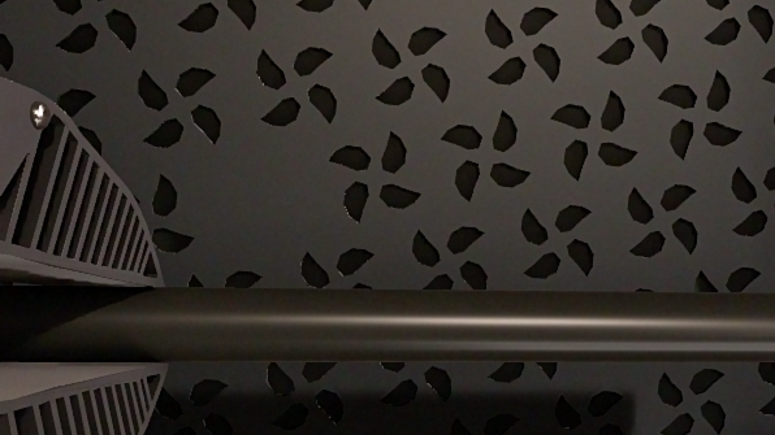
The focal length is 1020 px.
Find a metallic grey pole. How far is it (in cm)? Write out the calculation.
Position in the image: (343, 320)
Edge pixels: (405, 289), (405, 361)
Size in pixels = 361 - 289 = 72 px
Physical size ~ 1.3 cm
Distance from the camera = focal length * physical size / size in pixels = 1020 * 1.3 / 72 = 18.4 cm
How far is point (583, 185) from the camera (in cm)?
26.3
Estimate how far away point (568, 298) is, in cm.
18.6
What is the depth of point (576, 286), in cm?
26.6
